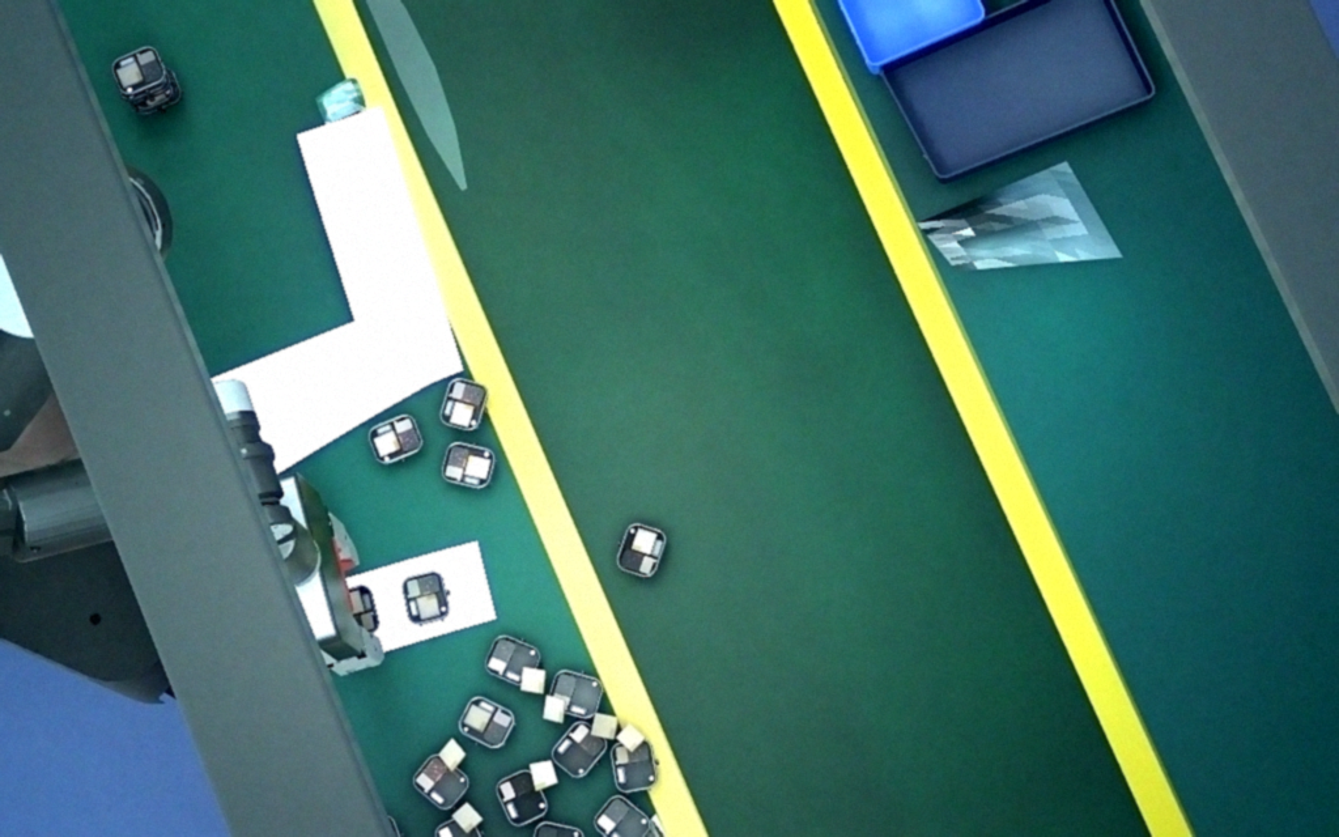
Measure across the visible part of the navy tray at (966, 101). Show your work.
True span ≈ 21.5 cm
Edge pixels: (906, 123), (1129, 34)
Apparent span = √((1129 - 906)² + (123 - 34)²) = 240 px
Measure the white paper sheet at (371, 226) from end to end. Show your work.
True span ≈ 26.2 cm
Edge pixels: (338, 120), (421, 386)
Apparent span = √((421 - 338)² + (386 - 120)²) = 279 px
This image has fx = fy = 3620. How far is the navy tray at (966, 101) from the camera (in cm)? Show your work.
Distance from the camera = focal length × true span / apparent span = 3620 × 21.5 / 240 = 324.3 cm
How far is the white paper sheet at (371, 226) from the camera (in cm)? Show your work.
Distance from the camera = focal length × true span / apparent span = 3620 × 26.2 / 279 = 339.9 cm
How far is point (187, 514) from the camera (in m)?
2.012
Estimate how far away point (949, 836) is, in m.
3.133
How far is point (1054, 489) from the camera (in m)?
3.183
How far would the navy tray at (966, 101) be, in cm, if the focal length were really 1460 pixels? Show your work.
Distance from the camera = focal length × true span / apparent span = 1460 × 21.5 / 240 = 130.8 cm
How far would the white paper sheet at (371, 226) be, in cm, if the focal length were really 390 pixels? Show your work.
Distance from the camera = focal length × true span / apparent span = 390 × 26.2 / 279 = 36.6 cm
